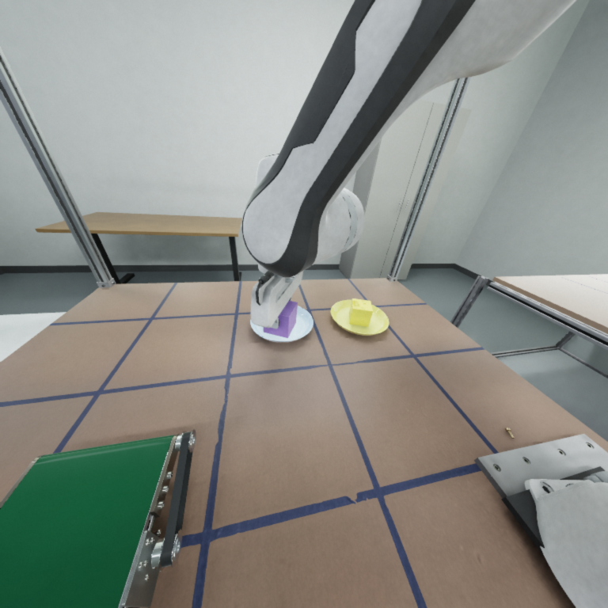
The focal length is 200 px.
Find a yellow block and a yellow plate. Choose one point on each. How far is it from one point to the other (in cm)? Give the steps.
Yellow block: at (359, 312), depth: about 59.9 cm
Yellow plate: at (341, 318), depth: about 65.3 cm
Offset in the image plane: about 5.0 cm
Depth offset = 65.3 - 59.9 = 5.4 cm
Total distance = sqrt(offset in the image plane^2 + depth offset^2) = sqrt(5.0^2 + 5.4^2) = 7.4 cm
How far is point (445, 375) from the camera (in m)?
0.493
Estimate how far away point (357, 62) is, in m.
0.127
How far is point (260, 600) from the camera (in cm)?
21.6
